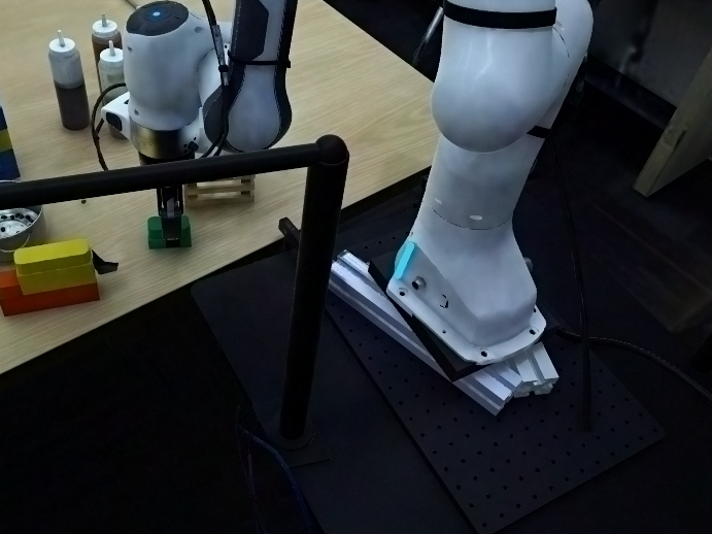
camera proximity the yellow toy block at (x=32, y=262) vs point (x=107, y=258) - the yellow toy block at (x=32, y=262)
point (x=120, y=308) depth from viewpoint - 98.5 centimeters
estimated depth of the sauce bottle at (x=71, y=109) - 118.1 centimeters
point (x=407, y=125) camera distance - 134.4 centimeters
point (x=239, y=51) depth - 75.1 centimeters
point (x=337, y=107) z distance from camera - 135.3 centimeters
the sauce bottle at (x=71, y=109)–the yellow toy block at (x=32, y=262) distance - 38.8 centimeters
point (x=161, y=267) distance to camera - 104.4 centimeters
